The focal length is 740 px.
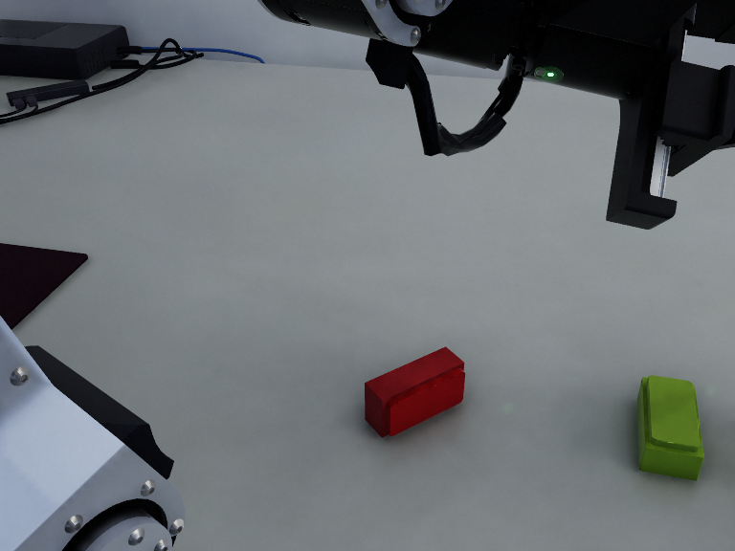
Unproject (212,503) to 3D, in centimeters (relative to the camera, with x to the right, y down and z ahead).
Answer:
(-8.8, 12.9, 42.1)

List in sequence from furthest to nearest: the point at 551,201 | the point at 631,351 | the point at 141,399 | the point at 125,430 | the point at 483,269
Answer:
the point at 551,201, the point at 483,269, the point at 631,351, the point at 141,399, the point at 125,430

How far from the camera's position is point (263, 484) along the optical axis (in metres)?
0.432

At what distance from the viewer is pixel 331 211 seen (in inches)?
28.16

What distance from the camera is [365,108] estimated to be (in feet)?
3.120

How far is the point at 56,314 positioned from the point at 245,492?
24.9 cm

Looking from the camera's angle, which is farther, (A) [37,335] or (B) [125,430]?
(A) [37,335]

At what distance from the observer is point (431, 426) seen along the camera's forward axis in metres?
0.470

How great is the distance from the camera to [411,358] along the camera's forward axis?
52.7 cm

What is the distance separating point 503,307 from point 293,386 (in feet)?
0.589

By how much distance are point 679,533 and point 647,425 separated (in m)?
0.064

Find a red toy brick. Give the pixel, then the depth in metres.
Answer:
[391, 399], 0.447 metres

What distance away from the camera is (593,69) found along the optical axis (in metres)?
0.306

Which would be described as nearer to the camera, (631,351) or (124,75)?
(631,351)

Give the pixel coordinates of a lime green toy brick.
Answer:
(668, 430)

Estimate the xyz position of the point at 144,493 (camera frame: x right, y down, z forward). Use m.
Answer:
(-0.068, 0.066, 0.226)

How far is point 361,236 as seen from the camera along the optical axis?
67.4cm

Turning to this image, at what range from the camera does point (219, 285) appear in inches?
24.04

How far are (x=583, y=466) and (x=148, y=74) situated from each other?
0.889 metres
